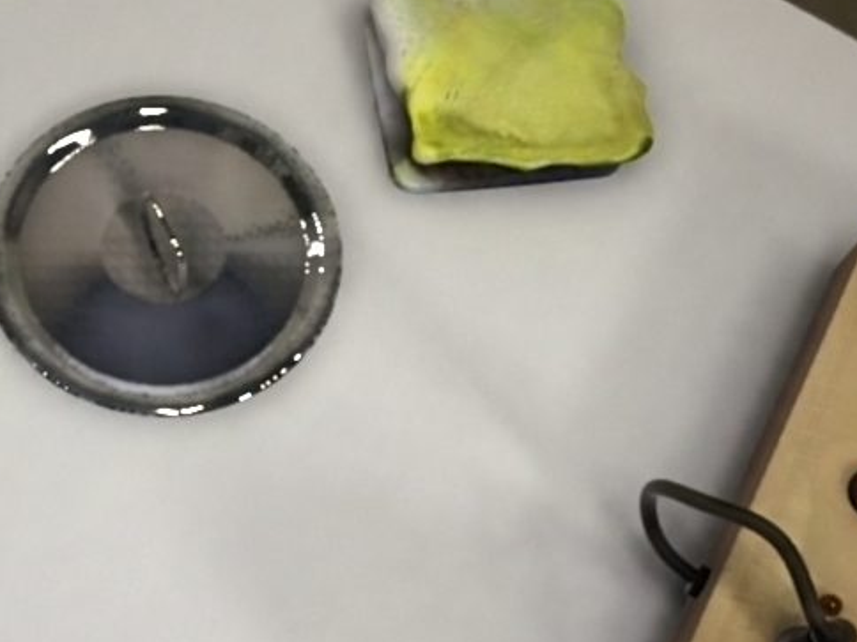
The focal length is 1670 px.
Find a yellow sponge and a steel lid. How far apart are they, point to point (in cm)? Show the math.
Yellow sponge: pixel (500, 94), depth ≈ 46.9 cm
Steel lid: pixel (147, 227), depth ≈ 46.4 cm
Offset across the image ≈ 10.6 cm
Depth offset = 46.9 − 46.4 = 0.5 cm
Distance = √(offset across the image² + depth offset²) = √(10.6² + 0.5²) = 10.6 cm
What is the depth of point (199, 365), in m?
0.453
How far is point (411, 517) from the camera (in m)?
0.443
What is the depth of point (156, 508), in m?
0.439
